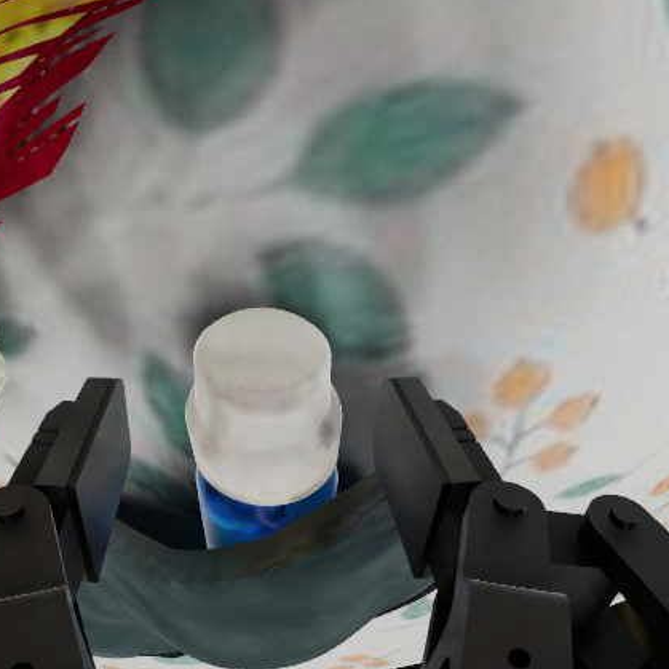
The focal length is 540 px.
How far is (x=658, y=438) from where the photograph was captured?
7.32 inches

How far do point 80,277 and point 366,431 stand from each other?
8.9 cm

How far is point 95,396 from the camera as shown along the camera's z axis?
0.09 metres

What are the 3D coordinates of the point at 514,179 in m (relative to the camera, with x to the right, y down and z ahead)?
(0.039, -0.032, 0.108)

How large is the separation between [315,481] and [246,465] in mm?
18

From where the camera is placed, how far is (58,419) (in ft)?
0.30

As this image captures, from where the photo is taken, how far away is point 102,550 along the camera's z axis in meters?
0.08

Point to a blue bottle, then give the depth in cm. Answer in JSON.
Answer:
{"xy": [259, 438], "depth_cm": 10.1}

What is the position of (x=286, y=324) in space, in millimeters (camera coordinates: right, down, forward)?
(-10, -2, 109)

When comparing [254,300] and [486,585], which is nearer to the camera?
[486,585]

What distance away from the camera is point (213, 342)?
103mm

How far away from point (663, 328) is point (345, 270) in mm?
102

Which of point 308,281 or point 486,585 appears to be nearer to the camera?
point 486,585

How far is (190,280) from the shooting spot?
0.11 meters

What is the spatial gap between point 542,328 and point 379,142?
0.07 metres

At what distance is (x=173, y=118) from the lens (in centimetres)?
8.9

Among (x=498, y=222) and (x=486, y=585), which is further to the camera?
(x=498, y=222)

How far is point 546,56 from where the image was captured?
3.56 inches
